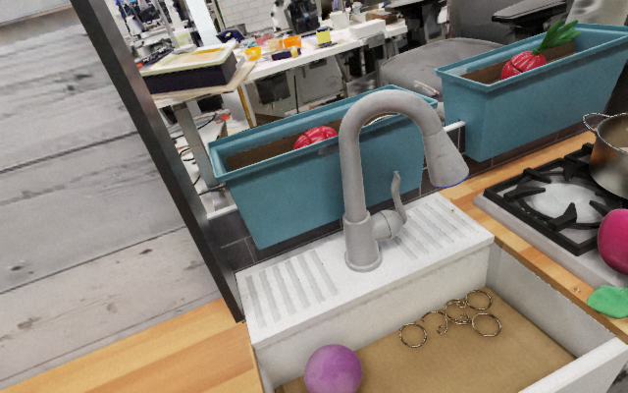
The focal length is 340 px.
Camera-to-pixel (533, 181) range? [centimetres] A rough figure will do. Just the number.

48

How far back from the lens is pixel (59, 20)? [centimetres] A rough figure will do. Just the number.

25

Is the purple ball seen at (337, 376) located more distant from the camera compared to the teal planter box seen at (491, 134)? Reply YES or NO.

NO

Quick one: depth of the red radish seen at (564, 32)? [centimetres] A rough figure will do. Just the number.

43

